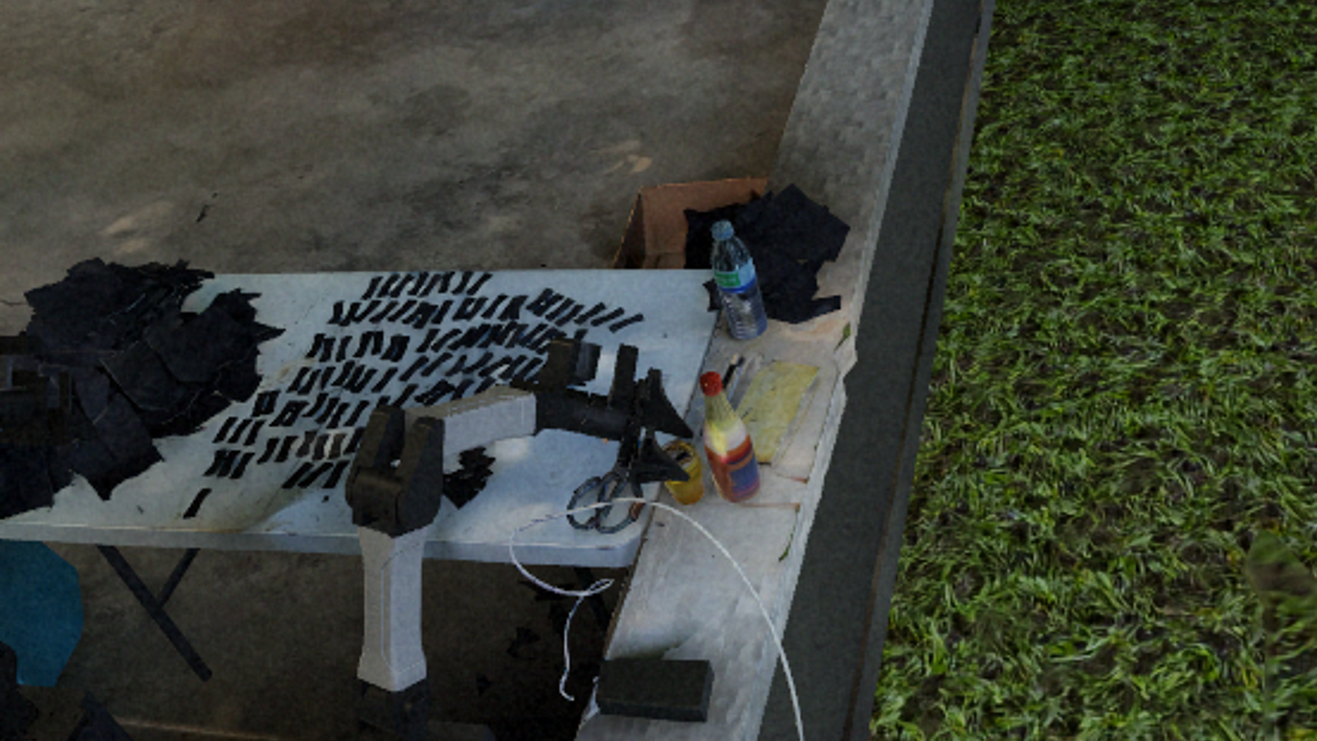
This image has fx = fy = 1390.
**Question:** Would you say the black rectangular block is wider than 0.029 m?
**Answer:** yep

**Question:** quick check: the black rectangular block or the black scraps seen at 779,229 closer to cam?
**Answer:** the black rectangular block

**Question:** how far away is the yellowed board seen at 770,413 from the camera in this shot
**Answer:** 2.0 m

